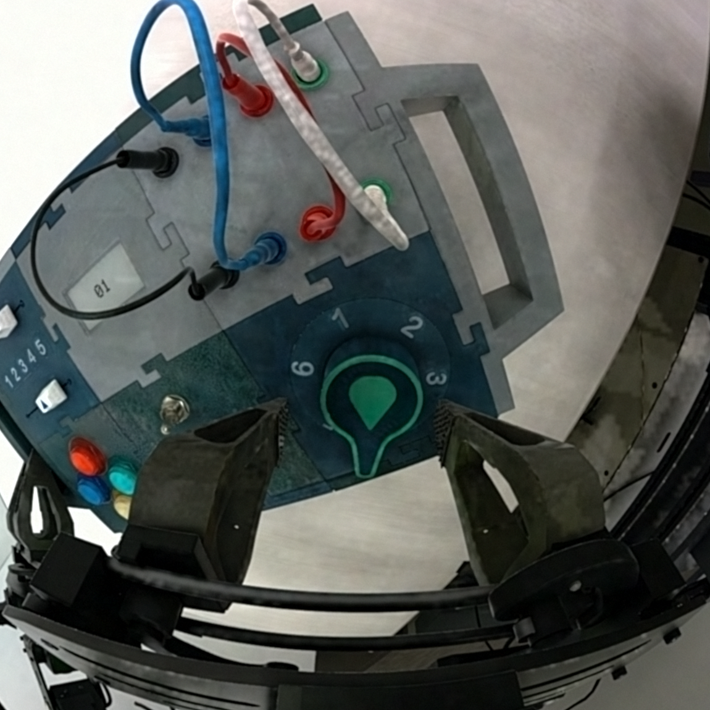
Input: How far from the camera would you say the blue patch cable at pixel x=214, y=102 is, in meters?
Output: 0.045
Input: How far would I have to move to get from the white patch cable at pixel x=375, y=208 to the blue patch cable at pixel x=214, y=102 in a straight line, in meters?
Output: 0.034
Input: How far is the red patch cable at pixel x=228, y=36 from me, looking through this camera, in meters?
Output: 0.056
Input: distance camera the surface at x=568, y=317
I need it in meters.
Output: 0.243
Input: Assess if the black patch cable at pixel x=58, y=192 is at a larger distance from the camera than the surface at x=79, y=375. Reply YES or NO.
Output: NO
